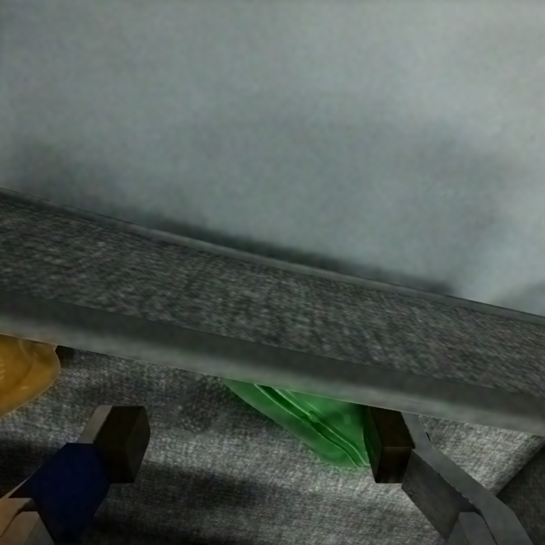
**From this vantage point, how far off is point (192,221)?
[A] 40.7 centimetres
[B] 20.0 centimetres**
[B]

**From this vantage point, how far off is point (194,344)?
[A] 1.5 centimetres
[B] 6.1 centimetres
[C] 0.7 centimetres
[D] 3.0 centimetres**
[B]

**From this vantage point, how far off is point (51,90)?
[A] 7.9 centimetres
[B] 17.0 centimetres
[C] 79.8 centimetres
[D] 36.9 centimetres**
[B]

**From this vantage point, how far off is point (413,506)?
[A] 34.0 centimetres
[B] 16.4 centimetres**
[B]

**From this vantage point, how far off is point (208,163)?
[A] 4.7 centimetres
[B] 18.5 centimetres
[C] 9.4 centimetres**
[B]

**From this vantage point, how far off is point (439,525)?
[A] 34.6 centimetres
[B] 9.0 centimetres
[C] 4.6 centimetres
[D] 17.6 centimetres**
[B]

